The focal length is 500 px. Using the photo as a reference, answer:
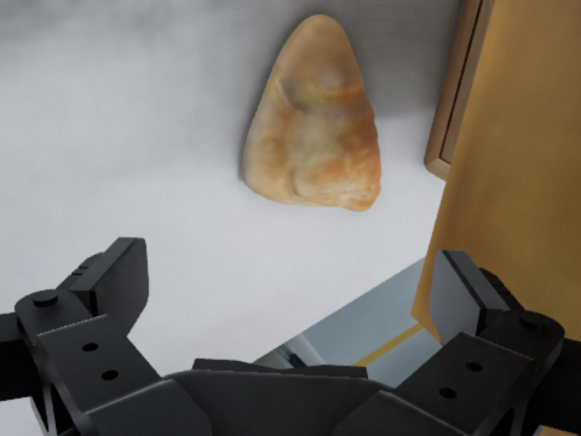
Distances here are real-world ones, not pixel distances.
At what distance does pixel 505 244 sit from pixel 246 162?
0.591 ft

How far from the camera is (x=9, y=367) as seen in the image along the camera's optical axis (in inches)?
3.95

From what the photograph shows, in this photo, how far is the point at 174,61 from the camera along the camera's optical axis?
27.7 cm

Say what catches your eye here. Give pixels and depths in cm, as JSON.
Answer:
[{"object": "golden-brown pastry", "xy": [291, 142], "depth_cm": 31.4}]

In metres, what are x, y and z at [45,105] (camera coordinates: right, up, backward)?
(-0.127, 0.058, -0.254)

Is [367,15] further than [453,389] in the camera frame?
Yes

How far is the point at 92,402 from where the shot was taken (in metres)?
0.068

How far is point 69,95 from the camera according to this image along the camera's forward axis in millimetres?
257

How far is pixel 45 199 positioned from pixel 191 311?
0.466ft

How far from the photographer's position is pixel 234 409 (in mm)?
77

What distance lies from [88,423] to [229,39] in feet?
0.849

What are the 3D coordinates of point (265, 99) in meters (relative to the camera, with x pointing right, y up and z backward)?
(-0.015, 0.072, -0.304)

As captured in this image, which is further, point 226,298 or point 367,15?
point 226,298

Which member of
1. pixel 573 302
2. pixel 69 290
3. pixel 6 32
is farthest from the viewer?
pixel 6 32

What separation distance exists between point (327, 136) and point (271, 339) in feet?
0.673

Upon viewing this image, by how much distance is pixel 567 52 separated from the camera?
15.2 centimetres

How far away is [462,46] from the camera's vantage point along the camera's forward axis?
1.215ft

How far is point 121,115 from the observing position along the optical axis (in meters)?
0.276
